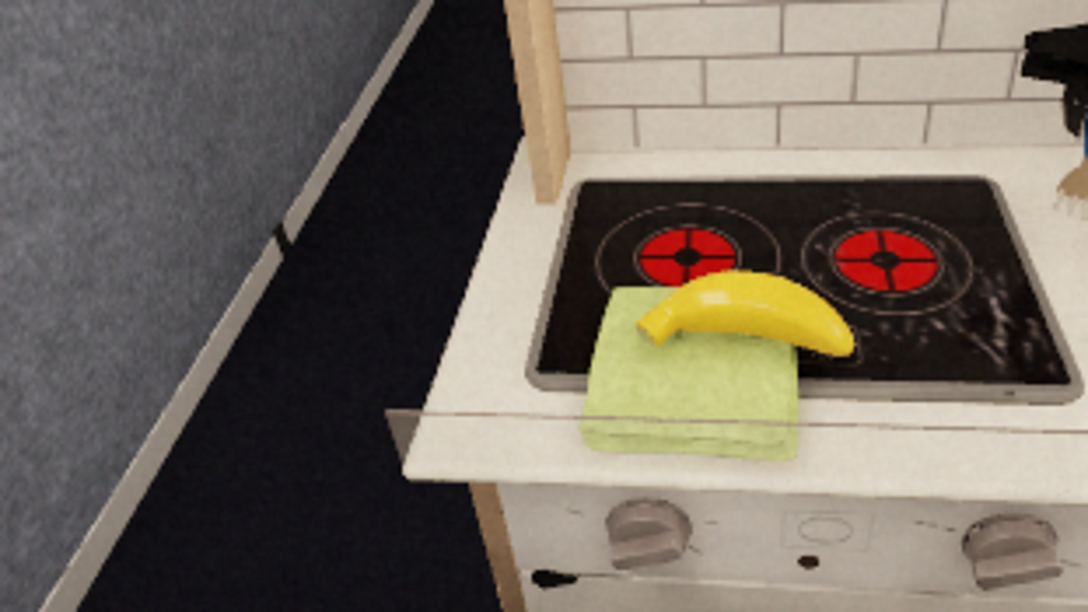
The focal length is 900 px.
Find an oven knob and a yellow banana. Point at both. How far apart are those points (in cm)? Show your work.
Oven knob: pixel (669, 533), depth: about 44.7 cm
Yellow banana: pixel (753, 299), depth: about 45.8 cm
Offset in the image plane: about 12.4 cm
Depth offset = 45.8 - 44.7 = 1.1 cm
Distance = sqrt(offset in the image plane^2 + depth offset^2) = sqrt(12.4^2 + 1.1^2) = 12.4 cm
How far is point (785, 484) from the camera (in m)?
0.42
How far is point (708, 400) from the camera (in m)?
0.45
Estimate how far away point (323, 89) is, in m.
1.66
